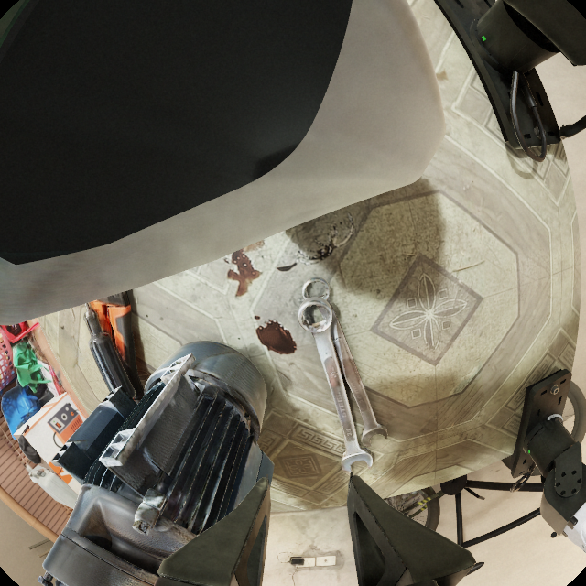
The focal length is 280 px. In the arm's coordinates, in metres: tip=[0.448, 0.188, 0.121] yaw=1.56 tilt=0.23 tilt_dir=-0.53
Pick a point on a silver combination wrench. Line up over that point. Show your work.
Silver combination wrench: pixel (342, 405)
Spot straight below the gripper: (319, 352)
Offset right in the picture ≈ 0.026 m
Offset up in the picture ≈ -0.061 m
Picture right, in the arm's axes = (cos(yaw), sin(yaw)) = (cos(1.56), sin(1.56)) = (0.011, 1.000)
Picture up, in the arm's axes = (-sin(yaw), cos(yaw)) = (-1.000, 0.011)
Move = offset right × picture right + offset up × picture up = 0.026 × (0.011, 1.000) + (-0.061) × (-1.000, 0.011) = (0.061, 0.025) m
Target = tip + move = (0.448, 0.188) + (0.061, 0.025) = (0.509, 0.213) m
Length of the move = √(0.061² + 0.025²) = 0.066 m
Lined up before the move (within 0.02 m)? 0.066 ≥ 0.02, so no
